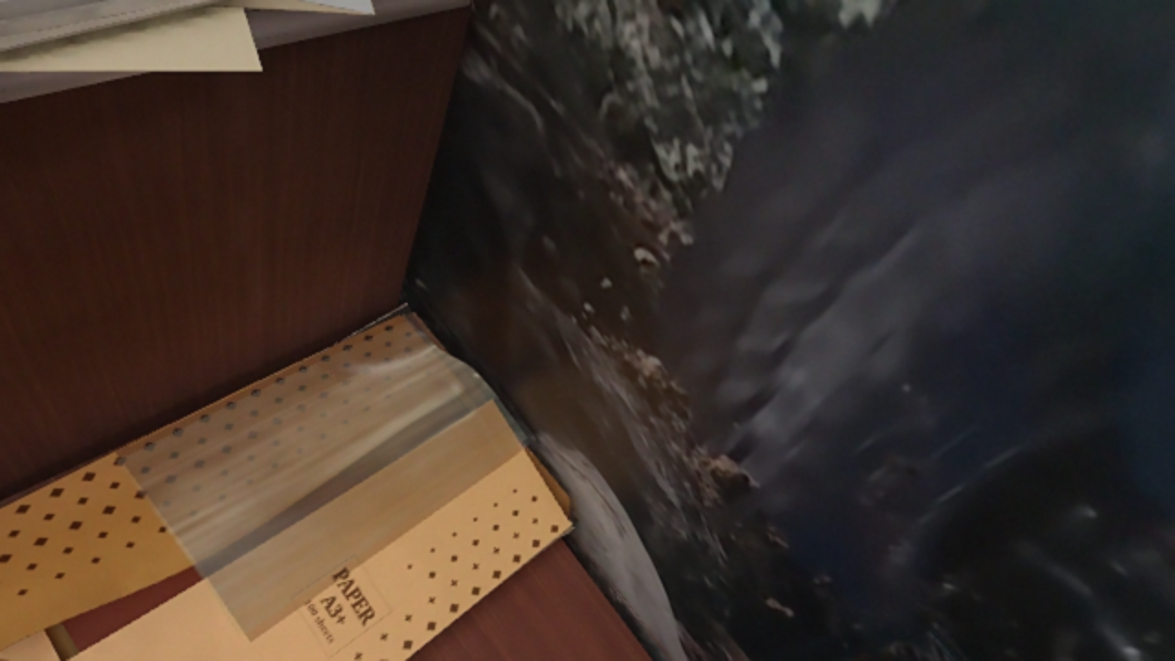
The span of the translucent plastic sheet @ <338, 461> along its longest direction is 0.338 metres.
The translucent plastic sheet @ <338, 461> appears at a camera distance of 0.790 metres.
